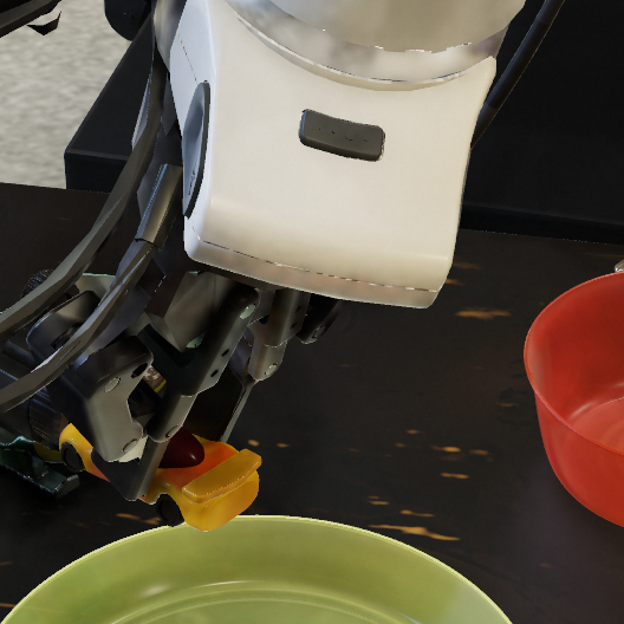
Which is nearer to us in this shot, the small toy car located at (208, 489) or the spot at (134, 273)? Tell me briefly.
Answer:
Looks like the spot at (134, 273).
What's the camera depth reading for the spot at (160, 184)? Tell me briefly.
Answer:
I'd say 61.9 cm.
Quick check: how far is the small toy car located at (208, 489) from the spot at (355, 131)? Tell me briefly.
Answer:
Estimated: 20.0 cm.
